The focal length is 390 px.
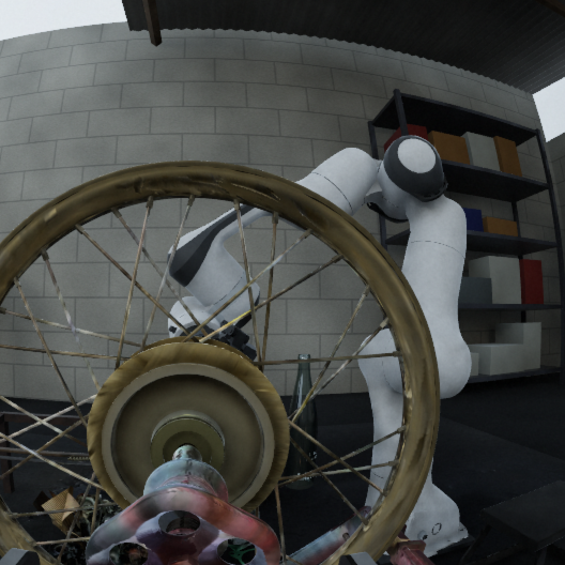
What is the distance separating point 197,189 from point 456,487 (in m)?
0.94

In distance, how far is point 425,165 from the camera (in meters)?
0.61

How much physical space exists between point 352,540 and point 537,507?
1.196 feet

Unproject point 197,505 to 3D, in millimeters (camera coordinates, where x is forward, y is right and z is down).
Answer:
(95, -21, 62)

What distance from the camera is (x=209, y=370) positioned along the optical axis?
0.23 meters

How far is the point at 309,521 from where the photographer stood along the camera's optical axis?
0.69 m

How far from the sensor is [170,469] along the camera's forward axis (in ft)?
0.48

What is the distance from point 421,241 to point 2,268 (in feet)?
2.00

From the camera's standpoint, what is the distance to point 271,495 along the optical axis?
0.82m

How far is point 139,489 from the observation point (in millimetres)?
220

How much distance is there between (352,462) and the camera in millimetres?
1052

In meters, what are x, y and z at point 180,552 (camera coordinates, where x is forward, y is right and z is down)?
(0.098, -0.028, 0.083)

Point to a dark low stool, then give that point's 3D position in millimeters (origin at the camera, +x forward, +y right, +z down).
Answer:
(536, 519), at (389, 363, 300)

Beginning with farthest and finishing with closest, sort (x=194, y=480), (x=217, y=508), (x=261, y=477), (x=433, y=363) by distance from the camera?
(x=433, y=363) > (x=261, y=477) > (x=194, y=480) > (x=217, y=508)

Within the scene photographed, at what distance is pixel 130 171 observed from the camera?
23.9 centimetres

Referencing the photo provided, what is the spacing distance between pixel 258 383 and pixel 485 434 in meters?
1.36

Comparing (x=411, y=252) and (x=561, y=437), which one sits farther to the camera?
(x=561, y=437)

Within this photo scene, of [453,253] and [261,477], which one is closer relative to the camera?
[261,477]
